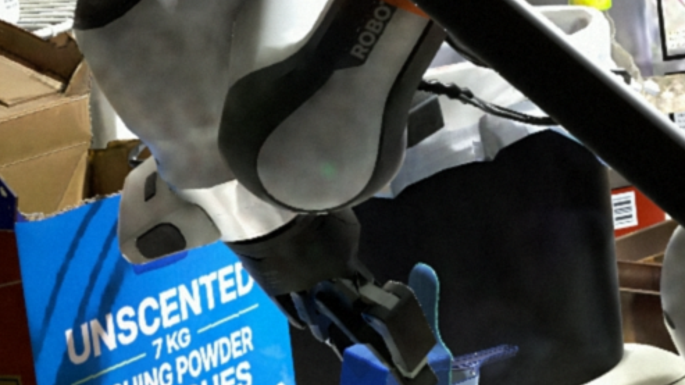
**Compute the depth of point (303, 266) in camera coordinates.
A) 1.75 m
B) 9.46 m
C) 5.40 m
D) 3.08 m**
A

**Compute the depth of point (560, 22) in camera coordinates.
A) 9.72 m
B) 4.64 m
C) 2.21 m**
C

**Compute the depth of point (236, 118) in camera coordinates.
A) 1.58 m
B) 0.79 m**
A

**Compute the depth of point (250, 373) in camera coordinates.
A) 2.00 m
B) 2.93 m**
A

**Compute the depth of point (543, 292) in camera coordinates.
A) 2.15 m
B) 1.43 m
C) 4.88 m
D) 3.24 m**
A

